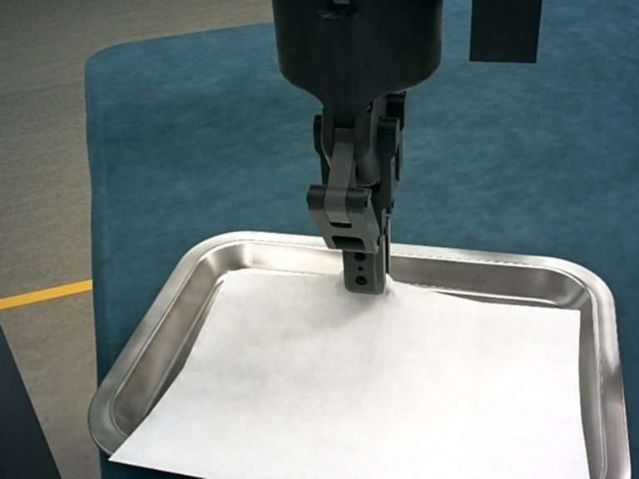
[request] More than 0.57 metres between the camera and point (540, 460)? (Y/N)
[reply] N.
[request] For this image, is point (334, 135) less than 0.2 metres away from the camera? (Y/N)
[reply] N.
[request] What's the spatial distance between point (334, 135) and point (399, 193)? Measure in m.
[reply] 0.24 metres.
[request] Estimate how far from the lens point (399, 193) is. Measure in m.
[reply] 0.57 metres.
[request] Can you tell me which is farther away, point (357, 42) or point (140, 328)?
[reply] Point (140, 328).
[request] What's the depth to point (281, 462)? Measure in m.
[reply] 0.35 metres.
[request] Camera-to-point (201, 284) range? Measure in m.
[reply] 0.48 metres.
